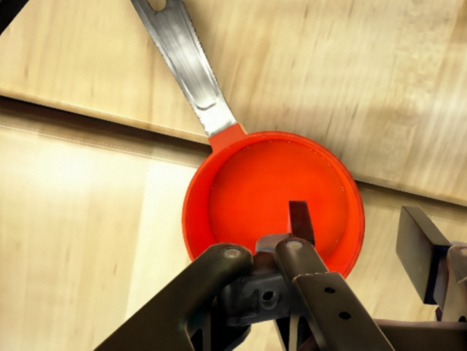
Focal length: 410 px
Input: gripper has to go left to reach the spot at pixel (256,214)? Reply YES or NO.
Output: YES
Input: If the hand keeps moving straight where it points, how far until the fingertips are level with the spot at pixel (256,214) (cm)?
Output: 2.4
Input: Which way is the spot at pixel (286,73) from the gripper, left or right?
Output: left
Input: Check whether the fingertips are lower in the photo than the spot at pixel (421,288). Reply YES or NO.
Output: NO
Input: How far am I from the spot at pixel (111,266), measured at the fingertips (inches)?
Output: 5.0
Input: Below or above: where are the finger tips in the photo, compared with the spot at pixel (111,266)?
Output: above
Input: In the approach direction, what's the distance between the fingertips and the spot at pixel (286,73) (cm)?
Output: 3.6
